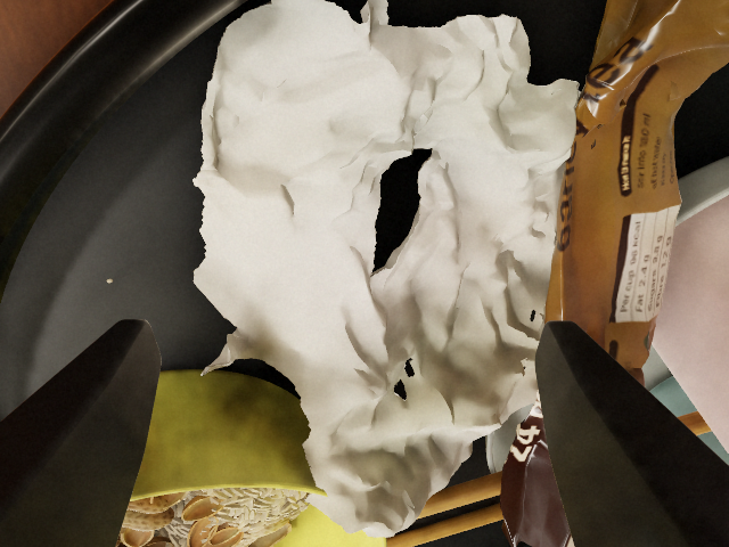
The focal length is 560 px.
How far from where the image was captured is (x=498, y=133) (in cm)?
11.2

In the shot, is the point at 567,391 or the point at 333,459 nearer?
the point at 567,391

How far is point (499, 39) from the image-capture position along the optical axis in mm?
106

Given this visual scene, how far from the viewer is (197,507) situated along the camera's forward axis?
18.0 centimetres

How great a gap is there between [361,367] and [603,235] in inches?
2.46

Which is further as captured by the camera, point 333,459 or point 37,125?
point 333,459

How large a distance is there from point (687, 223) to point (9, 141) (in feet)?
0.55

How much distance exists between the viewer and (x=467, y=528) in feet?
0.90

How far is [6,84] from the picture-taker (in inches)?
4.26

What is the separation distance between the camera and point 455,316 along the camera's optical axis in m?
0.14

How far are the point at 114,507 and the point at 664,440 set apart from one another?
0.236ft

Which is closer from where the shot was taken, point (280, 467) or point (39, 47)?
point (39, 47)

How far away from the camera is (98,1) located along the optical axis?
0.10 metres

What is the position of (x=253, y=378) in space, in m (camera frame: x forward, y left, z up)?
(0.164, 0.033, -0.031)

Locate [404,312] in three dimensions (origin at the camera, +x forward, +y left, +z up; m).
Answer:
(0.128, -0.009, -0.009)

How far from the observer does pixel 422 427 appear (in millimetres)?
138

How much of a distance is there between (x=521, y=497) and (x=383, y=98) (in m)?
0.12
